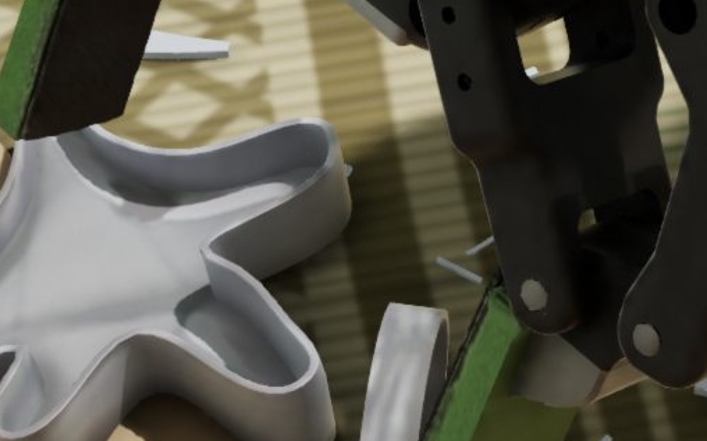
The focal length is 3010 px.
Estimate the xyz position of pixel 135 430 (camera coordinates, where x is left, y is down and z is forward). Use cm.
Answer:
(6.5, 6.3, 89.4)

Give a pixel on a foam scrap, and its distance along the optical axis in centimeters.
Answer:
[164,42], 98.4 centimeters

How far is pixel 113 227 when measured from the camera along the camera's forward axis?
3.048ft

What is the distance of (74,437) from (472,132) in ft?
1.607

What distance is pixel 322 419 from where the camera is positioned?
0.872 metres

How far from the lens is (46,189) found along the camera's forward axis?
93.8 cm

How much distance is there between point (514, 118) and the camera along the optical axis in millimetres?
392

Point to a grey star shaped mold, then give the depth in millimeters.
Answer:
(70, 285), 917 millimeters

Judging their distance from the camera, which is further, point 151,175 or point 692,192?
point 151,175

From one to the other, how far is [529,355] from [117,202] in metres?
0.533

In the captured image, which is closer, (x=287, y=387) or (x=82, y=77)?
(x=82, y=77)

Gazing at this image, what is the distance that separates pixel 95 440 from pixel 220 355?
4.6 cm

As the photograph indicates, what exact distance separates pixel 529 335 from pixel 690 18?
5.5 cm

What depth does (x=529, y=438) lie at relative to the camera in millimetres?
429

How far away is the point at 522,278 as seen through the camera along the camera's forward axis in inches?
15.80

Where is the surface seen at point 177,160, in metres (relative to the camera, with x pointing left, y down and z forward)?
(0.054, -0.018, 0.920)

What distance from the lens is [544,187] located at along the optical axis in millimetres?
396

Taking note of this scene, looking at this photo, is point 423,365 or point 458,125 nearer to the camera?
point 458,125

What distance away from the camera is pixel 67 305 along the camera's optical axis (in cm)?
91.2
